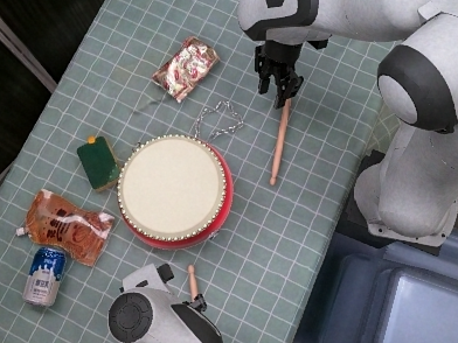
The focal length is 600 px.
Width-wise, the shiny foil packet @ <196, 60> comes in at 0.08 meters.
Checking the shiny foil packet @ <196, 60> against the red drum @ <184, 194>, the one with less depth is the red drum.
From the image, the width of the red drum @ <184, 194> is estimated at 0.23 meters.
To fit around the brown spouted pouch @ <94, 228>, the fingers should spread 0.09 meters.
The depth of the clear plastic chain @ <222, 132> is 1.37 meters.
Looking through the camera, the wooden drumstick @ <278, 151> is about 1.35 meters away.
